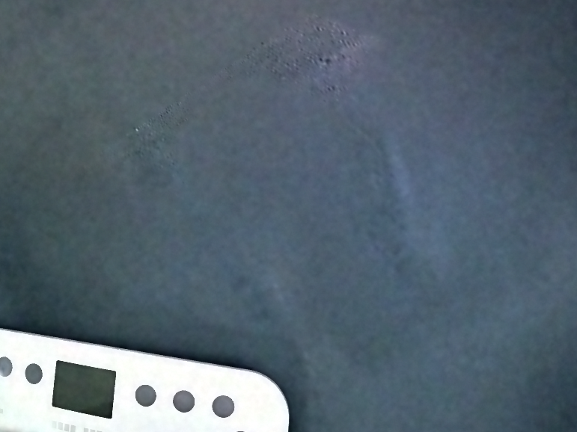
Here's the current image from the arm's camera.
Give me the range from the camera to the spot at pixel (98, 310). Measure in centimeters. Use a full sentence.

The spot at pixel (98, 310) appears at a camera distance of 20 centimetres.

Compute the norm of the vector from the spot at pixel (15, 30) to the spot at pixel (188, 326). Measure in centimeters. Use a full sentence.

A string stretched from the spot at pixel (15, 30) to the spot at pixel (188, 326) would measure 16 centimetres.

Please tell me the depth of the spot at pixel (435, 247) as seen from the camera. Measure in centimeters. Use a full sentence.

Seen from the camera, the spot at pixel (435, 247) lies at a depth of 20 centimetres.

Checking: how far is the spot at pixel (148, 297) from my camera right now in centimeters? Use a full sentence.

In this image, the depth of the spot at pixel (148, 297) is roughly 20 centimetres.

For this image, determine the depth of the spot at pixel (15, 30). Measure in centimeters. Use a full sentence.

From the viewpoint of this photo, the spot at pixel (15, 30) is 20 centimetres away.

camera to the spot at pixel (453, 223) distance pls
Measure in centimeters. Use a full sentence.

Measured from the camera, the spot at pixel (453, 223) is 20 centimetres away.

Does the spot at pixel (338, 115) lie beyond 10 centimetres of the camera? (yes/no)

yes

